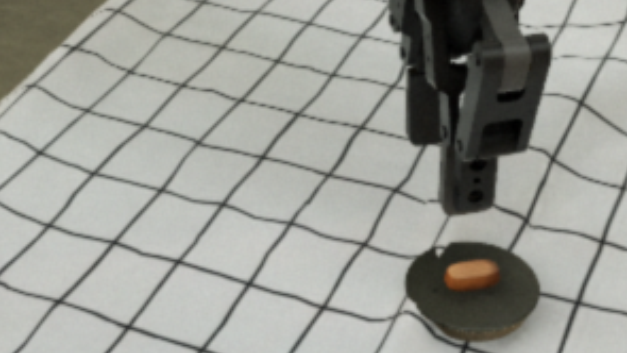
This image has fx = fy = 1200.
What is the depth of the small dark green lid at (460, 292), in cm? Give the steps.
Real span ~ 5.9 cm
Opposite edges: (406, 292), (539, 292)
Span in the image = 539 - 406 = 133 px
Distance from the camera = focal length * real span / span in the image = 1200 * 5.9 / 133 = 53.2 cm
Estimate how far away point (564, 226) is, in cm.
58.9
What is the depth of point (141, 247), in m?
0.592
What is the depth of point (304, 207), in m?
0.612
